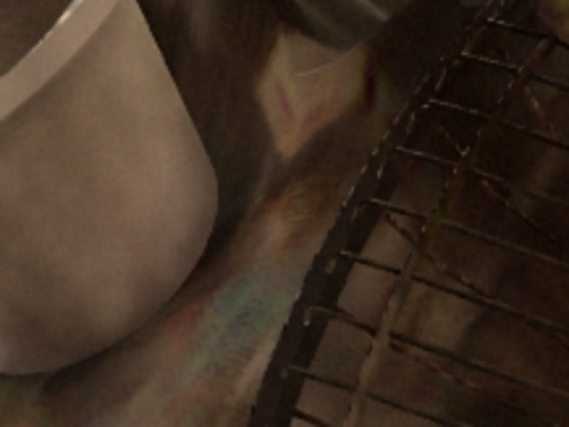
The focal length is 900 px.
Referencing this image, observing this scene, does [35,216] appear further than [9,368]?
No

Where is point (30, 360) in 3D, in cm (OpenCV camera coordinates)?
(-7.4, 4.3, 26.5)

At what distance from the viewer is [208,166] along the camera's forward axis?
0.290 meters

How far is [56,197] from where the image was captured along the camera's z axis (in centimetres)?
22.5

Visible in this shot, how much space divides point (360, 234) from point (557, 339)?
0.216ft

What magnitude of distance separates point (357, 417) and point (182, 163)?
13.6 centimetres

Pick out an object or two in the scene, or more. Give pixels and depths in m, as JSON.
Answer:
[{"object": "off-white tapered container", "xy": [11, 43], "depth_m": 0.308}]

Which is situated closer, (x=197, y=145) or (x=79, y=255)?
(x=79, y=255)

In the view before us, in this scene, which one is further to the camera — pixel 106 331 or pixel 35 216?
pixel 106 331

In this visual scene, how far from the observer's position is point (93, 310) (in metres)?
0.255

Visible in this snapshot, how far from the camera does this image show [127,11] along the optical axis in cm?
23.6

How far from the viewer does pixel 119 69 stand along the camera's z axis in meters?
0.229

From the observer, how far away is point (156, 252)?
0.260 meters

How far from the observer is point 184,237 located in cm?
26.9

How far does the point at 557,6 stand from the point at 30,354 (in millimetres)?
179

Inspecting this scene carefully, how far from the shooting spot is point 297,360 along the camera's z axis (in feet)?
0.605

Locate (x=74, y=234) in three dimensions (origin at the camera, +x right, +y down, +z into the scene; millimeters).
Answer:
(-55, 5, 235)

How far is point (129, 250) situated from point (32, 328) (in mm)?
35
